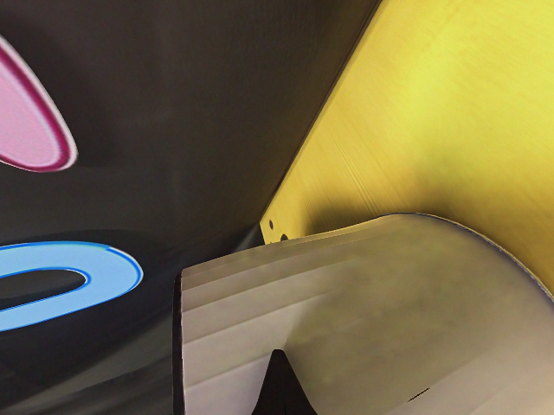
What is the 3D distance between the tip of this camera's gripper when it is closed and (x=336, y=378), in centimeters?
2.8

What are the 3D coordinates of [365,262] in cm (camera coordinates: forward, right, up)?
(14.7, 6.3, -4.2)

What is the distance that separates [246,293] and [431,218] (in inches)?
8.20

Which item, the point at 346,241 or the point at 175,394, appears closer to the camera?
the point at 175,394

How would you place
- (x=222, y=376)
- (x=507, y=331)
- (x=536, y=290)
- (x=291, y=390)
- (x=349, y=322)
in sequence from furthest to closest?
1. (x=536, y=290)
2. (x=507, y=331)
3. (x=349, y=322)
4. (x=222, y=376)
5. (x=291, y=390)

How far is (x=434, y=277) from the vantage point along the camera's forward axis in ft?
0.477

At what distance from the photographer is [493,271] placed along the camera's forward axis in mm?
158

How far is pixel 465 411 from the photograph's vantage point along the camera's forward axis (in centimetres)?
10.5

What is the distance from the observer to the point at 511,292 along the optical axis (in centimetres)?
14.9

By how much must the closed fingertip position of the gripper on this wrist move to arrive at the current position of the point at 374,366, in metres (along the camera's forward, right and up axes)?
(0.010, 0.047, -0.008)

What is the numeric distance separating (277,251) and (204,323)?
73 mm

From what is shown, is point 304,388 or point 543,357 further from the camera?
point 543,357

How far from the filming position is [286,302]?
112 millimetres

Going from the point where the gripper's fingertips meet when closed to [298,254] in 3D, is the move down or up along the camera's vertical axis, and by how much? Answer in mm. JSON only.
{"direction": "up", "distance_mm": 33}

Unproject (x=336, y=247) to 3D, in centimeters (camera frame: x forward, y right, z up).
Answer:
(16.2, 4.6, -3.4)

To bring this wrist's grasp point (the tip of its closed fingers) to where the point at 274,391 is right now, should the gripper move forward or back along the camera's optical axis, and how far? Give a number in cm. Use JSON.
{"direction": "back", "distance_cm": 2.9}

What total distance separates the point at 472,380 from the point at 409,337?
0.131 ft

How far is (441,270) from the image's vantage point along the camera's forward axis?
0.496ft

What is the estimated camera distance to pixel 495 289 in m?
0.148

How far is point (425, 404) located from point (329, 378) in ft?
0.168

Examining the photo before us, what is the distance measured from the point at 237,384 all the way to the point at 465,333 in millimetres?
135

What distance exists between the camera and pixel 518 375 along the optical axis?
0.124 metres

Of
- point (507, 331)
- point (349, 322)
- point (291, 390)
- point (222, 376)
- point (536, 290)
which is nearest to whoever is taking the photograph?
point (291, 390)

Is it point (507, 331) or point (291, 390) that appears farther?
point (507, 331)

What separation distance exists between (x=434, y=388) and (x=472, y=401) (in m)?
0.026

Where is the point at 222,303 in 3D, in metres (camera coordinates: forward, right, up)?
(0.110, -0.031, -0.055)

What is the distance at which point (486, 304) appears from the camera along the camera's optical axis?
139 mm
